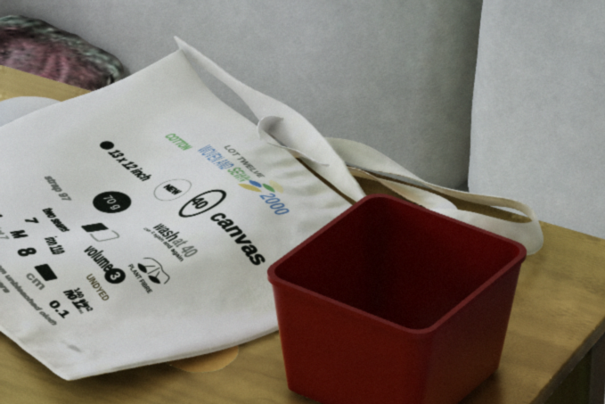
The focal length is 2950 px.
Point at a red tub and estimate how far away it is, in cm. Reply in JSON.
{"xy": [409, 350], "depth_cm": 190.1}
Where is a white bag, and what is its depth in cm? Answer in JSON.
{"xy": [152, 239], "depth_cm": 212.4}
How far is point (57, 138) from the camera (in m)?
2.252
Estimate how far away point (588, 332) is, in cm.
207.2
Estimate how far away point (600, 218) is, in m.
3.085
